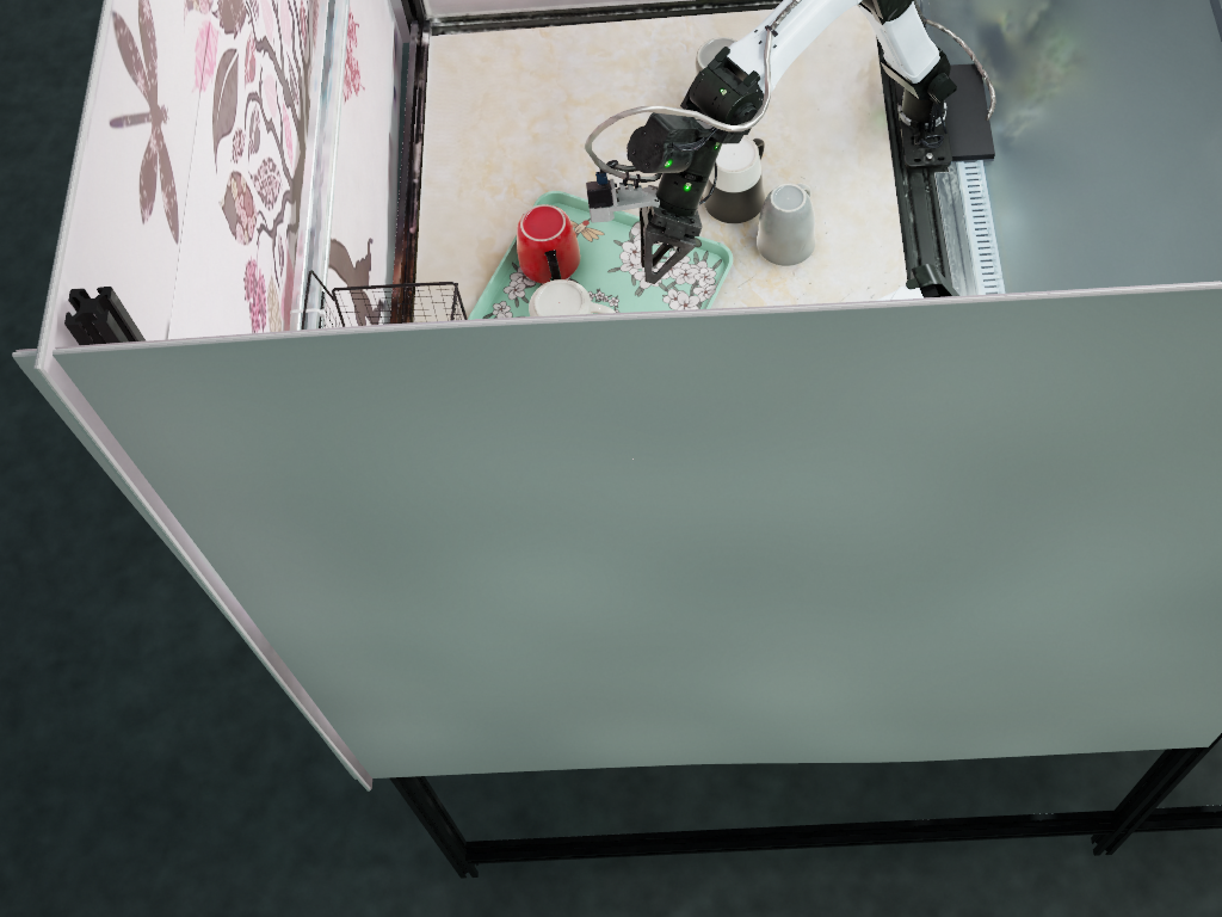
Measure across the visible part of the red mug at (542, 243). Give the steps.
Physical size ≈ 8.6 cm
Endpoints: (516, 249), (576, 236)
Size in pixels = √((576 - 516)² + (249 - 236)²) = 61 px
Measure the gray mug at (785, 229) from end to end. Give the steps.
Physical size ≈ 12.0 cm
Endpoints: (783, 184), (787, 266)
Size in pixels = √((787 - 783)² + (266 - 184)²) = 82 px
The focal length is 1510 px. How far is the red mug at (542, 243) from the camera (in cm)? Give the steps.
Depth = focal length × physical size / size in pixels = 1510 × 8.6 / 61 = 212.9 cm
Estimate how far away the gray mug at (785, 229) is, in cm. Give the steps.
Depth = focal length × physical size / size in pixels = 1510 × 12.0 / 82 = 221.0 cm
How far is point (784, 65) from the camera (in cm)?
184.6
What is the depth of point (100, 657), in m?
2.767
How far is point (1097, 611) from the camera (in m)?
1.483
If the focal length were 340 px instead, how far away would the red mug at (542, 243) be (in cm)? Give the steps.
Depth = focal length × physical size / size in pixels = 340 × 8.6 / 61 = 47.9 cm
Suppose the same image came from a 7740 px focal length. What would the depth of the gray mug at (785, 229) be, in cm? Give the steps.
Depth = focal length × physical size / size in pixels = 7740 × 12.0 / 82 = 1132.7 cm
